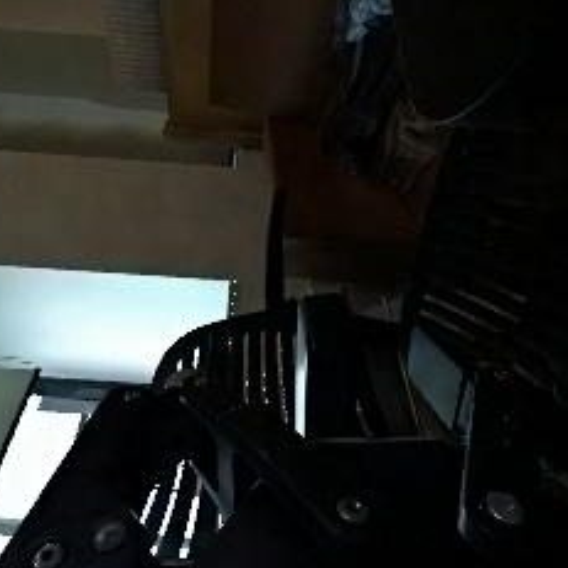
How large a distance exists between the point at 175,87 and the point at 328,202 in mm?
792

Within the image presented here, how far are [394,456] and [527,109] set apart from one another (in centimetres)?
6.8

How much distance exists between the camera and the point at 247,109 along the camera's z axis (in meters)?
1.182

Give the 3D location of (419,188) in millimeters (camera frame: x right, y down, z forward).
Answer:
(234, -167, 810)

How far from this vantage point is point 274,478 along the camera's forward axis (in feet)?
0.246

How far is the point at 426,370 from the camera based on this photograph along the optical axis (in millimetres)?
153

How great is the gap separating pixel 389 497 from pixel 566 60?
0.237 feet

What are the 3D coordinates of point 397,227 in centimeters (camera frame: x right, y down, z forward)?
(20.0, -9.9, 82.4)

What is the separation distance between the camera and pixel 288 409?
0.536 metres

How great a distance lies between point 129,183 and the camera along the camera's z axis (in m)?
1.236

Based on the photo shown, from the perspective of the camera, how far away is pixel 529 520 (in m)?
0.068

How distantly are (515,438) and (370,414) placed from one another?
496 mm

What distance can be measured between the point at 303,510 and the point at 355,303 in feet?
2.498

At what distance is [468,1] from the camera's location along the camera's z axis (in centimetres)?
6.6

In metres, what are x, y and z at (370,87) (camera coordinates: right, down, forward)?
(0.132, -0.322, 0.745)

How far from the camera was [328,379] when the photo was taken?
0.139 meters

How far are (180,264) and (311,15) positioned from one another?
63.9 centimetres

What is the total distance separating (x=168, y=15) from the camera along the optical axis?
3.936ft
